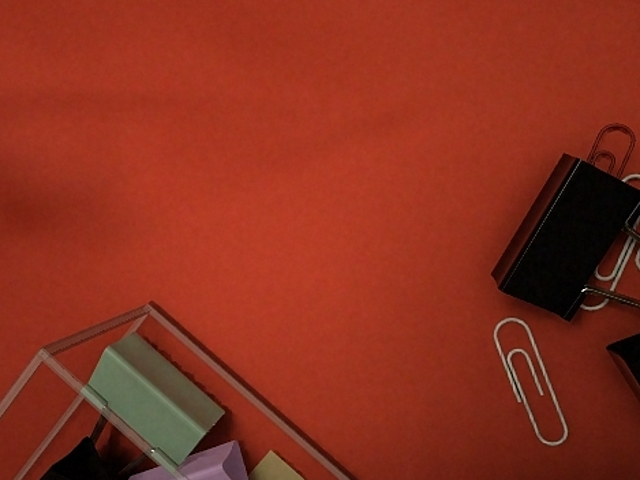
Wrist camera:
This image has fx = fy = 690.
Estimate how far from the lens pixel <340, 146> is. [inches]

6.5 in.

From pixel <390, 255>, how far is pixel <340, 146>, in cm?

2.9 cm.

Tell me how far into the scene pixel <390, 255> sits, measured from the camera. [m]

0.166 m.

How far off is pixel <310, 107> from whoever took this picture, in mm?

162 mm.

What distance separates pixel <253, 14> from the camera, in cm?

16.3 cm.

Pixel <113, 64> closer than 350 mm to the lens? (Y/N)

Y.

